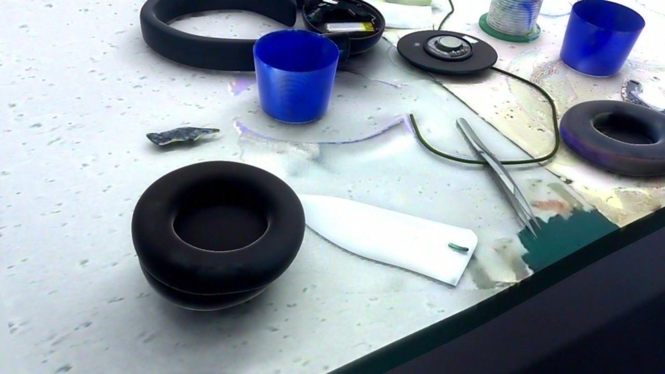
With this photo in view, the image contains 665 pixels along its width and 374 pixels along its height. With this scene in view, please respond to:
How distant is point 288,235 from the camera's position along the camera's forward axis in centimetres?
33.1

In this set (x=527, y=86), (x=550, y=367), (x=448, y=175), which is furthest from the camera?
(x=550, y=367)

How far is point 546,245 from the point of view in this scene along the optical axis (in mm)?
406

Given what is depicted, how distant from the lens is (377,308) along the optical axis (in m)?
0.358

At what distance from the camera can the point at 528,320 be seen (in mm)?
1284

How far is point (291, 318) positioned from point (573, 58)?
1.272ft

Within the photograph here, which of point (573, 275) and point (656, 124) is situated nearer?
point (656, 124)

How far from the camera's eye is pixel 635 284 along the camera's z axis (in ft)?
4.529

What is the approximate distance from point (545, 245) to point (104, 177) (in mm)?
300

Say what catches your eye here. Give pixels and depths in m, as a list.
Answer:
- black ear cushion (254, 229): 0.353 m
- grey metal tweezers (476, 144): 0.476 m
- dark ear cushion ring (573, 127): 0.479 m
- white flat tapered slab (393, 234): 0.393 m
- blue plastic cup (306, 54): 0.507 m

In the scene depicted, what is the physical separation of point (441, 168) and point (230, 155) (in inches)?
6.12

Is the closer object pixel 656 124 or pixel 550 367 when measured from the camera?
pixel 656 124

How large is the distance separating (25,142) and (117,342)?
0.195 metres

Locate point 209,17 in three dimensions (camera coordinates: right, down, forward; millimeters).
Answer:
(-121, -167, 607)

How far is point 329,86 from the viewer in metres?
0.475

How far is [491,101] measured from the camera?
532 mm

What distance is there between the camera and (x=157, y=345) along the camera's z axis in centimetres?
32.9

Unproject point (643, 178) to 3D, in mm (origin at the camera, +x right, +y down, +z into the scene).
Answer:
(236, -6, 467)
